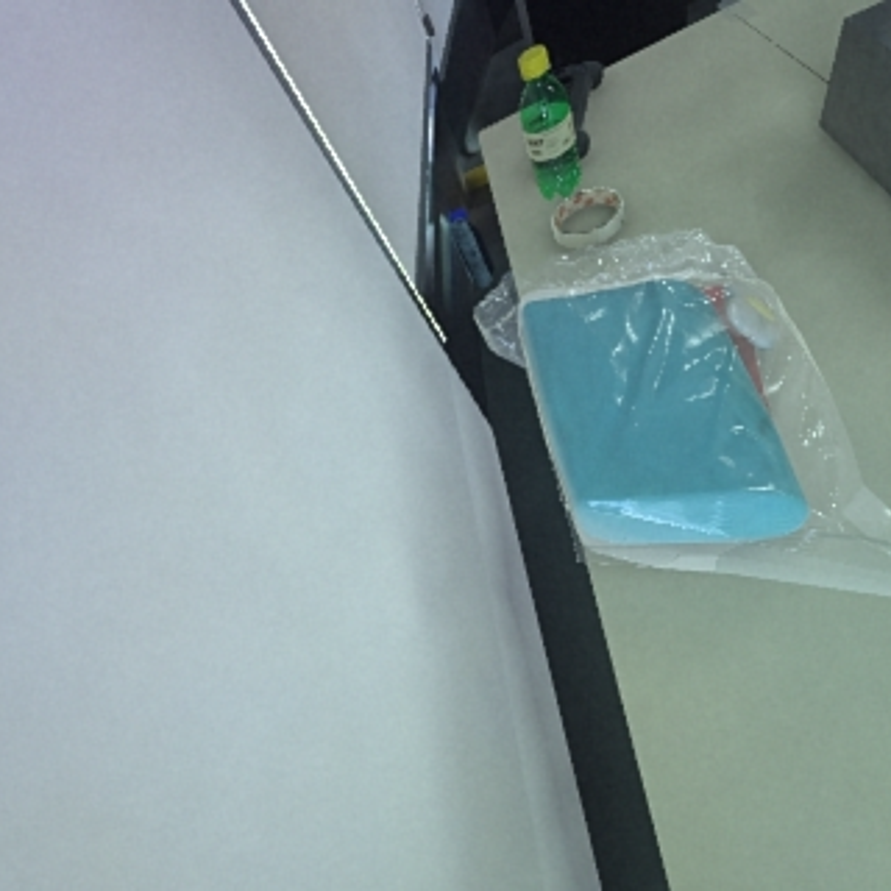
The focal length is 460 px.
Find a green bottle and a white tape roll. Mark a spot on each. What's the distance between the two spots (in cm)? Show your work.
Green bottle: at (544, 146), depth ≈ 54.8 cm
White tape roll: at (616, 201), depth ≈ 55.1 cm
Gap in the image plane ≈ 11.0 cm
Depth gap = 55.1 − 54.8 = 0.3 cm
Straight-line distance = √(gap in the image plane² + depth gap²) = √(11.0² + 0.3²) = 11.0 cm
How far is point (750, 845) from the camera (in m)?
0.261
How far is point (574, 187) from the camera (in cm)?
61.5
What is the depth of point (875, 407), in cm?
34.5
